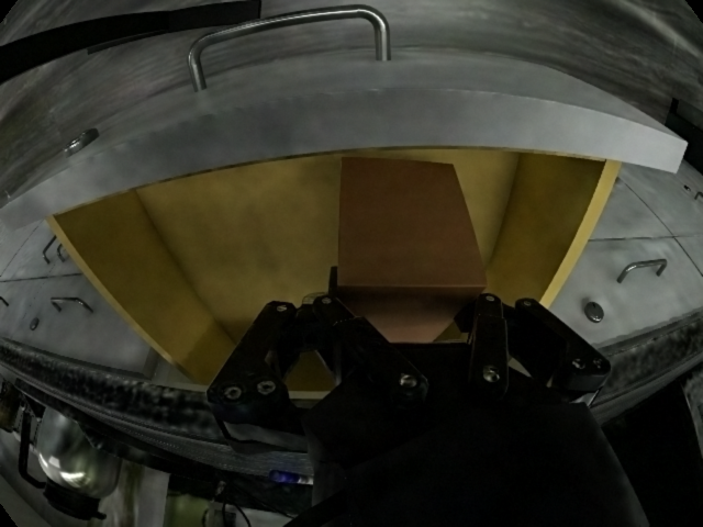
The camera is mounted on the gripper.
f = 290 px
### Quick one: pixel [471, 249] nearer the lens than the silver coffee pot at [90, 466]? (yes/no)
yes

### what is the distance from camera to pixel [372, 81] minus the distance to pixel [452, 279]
-1.6 in

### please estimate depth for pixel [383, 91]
2.8 in

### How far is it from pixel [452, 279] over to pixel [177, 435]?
9.7 in

